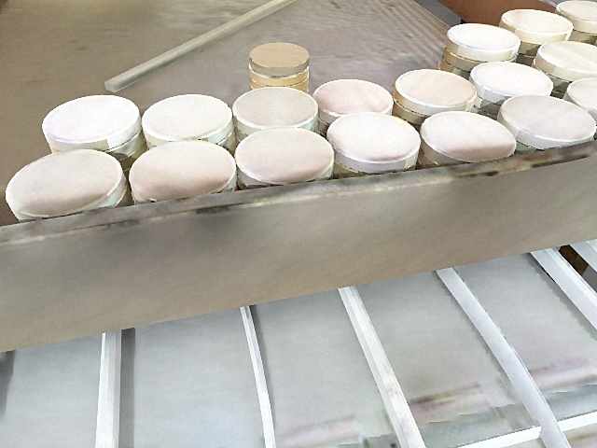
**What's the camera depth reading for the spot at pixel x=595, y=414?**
165 millimeters

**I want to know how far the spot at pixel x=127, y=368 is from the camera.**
186 millimeters

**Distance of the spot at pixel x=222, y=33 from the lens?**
363 millimeters

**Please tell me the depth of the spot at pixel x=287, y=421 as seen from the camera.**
170 millimeters

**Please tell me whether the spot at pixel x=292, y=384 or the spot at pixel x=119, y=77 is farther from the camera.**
the spot at pixel x=119, y=77

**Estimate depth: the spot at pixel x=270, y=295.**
181 millimeters

